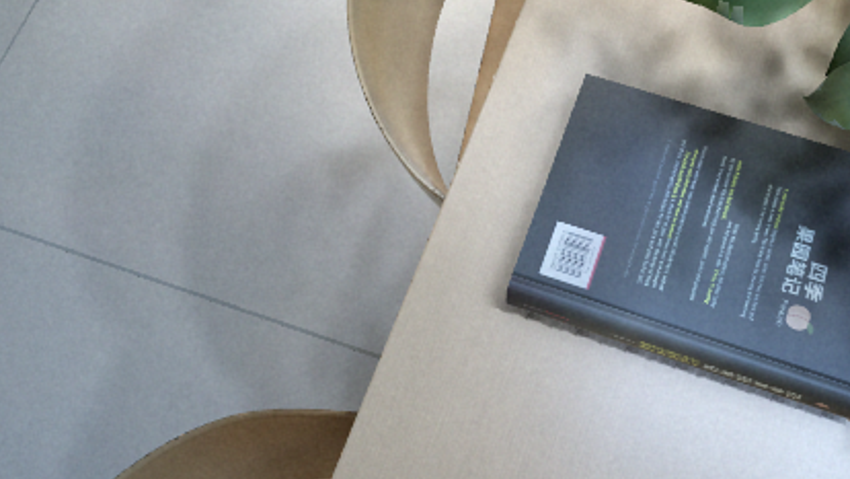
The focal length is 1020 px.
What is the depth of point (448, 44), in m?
1.646
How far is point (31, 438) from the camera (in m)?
1.434
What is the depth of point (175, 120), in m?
1.611
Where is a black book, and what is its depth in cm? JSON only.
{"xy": [764, 284], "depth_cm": 67.5}
